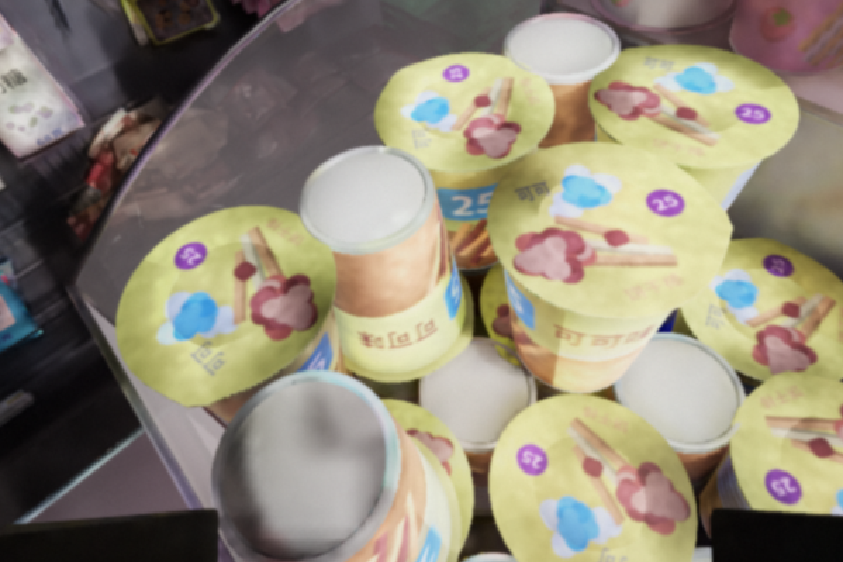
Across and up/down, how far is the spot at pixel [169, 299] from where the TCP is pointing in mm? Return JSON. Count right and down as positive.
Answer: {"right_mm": -84, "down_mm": -34}
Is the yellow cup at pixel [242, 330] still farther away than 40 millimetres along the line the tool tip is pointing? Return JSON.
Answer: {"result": true}
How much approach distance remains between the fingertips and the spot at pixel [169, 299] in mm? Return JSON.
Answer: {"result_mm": 86}
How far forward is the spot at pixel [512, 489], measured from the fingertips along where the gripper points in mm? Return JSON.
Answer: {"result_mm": 117}
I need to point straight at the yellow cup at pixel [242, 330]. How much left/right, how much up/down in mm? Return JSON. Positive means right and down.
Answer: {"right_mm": -57, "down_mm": -26}
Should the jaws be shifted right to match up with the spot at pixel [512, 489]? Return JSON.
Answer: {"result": true}
